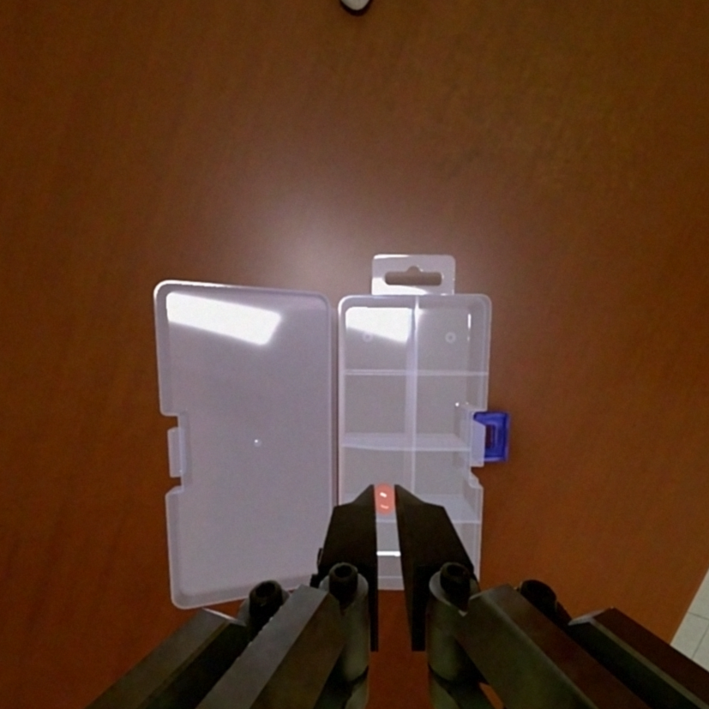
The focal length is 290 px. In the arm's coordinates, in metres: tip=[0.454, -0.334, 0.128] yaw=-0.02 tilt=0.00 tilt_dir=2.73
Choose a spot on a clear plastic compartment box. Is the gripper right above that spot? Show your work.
Clear plastic compartment box: at (250, 483)
Going straight down, the gripper lands at: (381, 463)
Gap right in the image ~ -0.061 m
Gap up in the image ~ -0.002 m
Image right, in the arm's axes = (cos(yaw), sin(yaw)) = (cos(-0.02), sin(-0.02)) = (1.000, -0.020)
Image up, in the arm's axes = (-sin(yaw), cos(yaw)) = (0.020, 1.000)
Move = gap right * image right + gap up * image up = -0.061 * (1.000, -0.020) + (-0.002) * (0.020, 1.000) = (-0.061, -0.001) m
Goal = tip + move = (0.454, -0.334) + (-0.061, -0.001) = (0.393, -0.335) m
Distance to move = sqrt((-0.061)**2 + (-0.001)**2) = 0.061 m
Lined up (within 0.02 m)? 0.061 >= 0.02, so no
